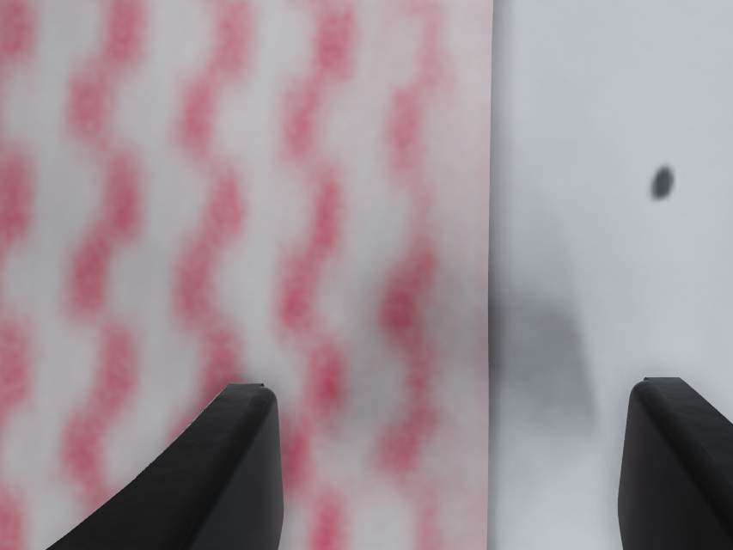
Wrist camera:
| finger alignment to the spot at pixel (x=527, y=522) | 0.4 inches to the right and 0.8 inches down |
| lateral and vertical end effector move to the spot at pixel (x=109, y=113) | 1.9 inches to the left and 1.4 inches up |
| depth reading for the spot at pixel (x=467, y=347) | 4.6 inches |
